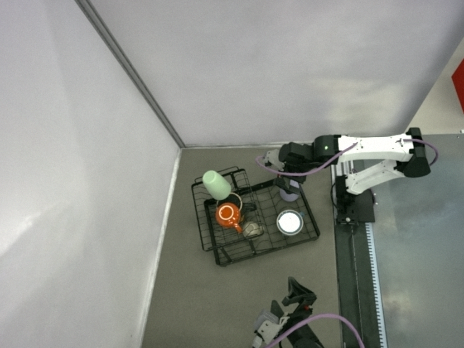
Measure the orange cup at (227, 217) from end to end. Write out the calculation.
True size ≈ 8.5 cm
Opposite edges: (226, 203), (229, 228)
Apparent size = √((229 - 226)² + (228 - 203)²) = 25 px
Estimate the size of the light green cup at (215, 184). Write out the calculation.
True size ≈ 12.1 cm
Opposite edges: (204, 173), (227, 196)
Apparent size = √((227 - 204)² + (196 - 173)²) = 33 px
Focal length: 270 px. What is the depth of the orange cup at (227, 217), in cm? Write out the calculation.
Depth = focal length × true size / apparent size = 270 × 8.5 / 25 = 91.8 cm
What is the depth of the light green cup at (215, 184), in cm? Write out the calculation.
Depth = focal length × true size / apparent size = 270 × 12.1 / 33 = 99.0 cm
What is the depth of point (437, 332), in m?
0.86
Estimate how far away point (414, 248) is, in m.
0.97
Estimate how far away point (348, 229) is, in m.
1.04
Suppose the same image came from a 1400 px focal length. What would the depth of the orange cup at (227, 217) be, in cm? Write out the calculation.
Depth = focal length × true size / apparent size = 1400 × 8.5 / 25 = 476.0 cm
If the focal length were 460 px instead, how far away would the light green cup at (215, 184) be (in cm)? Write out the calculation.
Depth = focal length × true size / apparent size = 460 × 12.1 / 33 = 168.7 cm
